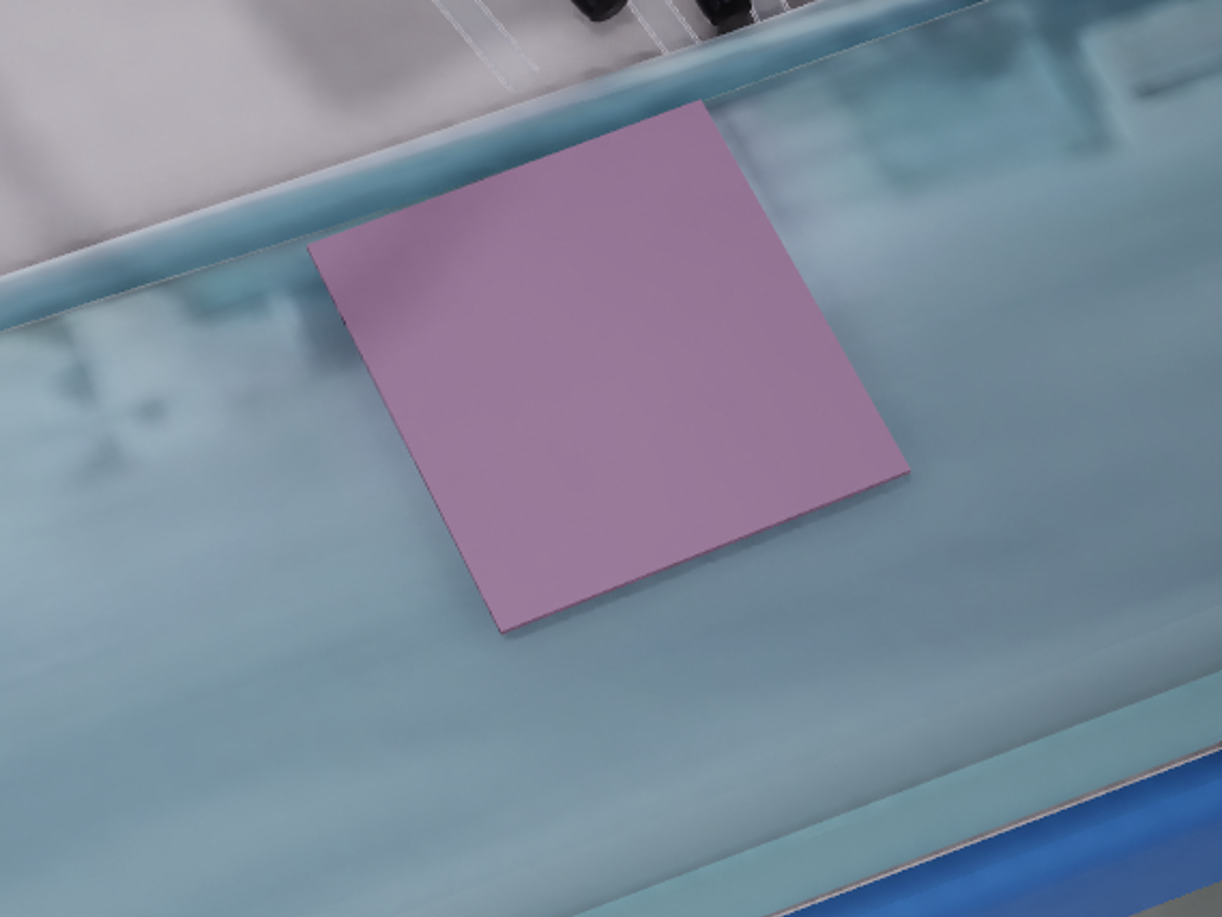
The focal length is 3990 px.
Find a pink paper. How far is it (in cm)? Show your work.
Location: (537, 374)
Edge pixels: (404, 440), (804, 281)
Span in the image = √((804 − 404)² + (440 − 281)²) = 430 px
Physical span ≈ 6.0 cm
Depth = focal length × physical span ÷ span in the image = 3990 × 6.0 ÷ 430 = 55.7 cm
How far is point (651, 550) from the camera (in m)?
0.525
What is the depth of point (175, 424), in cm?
53.6
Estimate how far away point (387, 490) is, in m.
0.532
